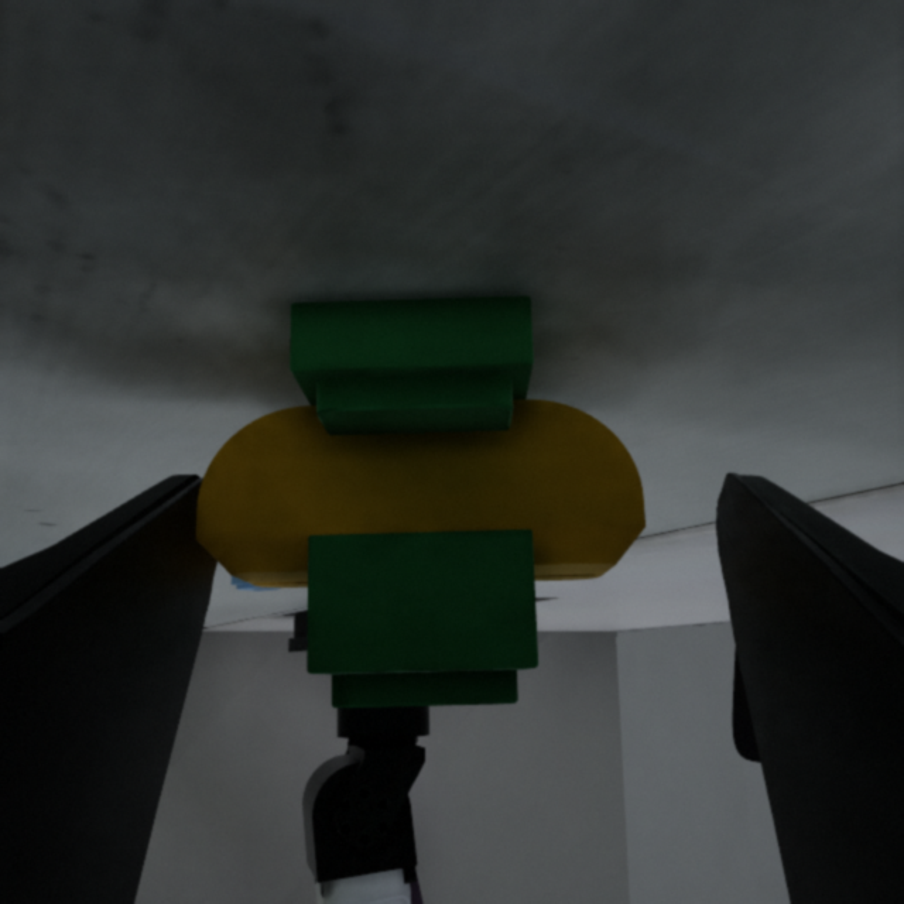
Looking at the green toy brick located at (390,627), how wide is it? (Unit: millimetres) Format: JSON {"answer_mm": 32}
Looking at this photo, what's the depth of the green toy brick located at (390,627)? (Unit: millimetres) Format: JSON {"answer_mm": 132}
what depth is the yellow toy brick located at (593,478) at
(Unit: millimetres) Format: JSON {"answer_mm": 137}
